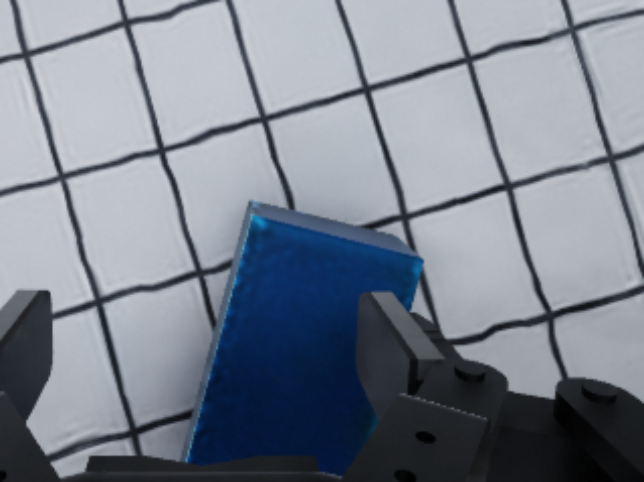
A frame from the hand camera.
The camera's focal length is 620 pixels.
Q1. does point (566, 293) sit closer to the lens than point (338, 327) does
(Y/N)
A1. N

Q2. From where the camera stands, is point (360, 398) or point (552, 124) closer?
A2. point (360, 398)

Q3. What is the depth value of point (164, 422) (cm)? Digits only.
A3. 22.3

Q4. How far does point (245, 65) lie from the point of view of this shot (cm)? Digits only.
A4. 21.4

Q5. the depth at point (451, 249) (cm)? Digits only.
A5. 23.0

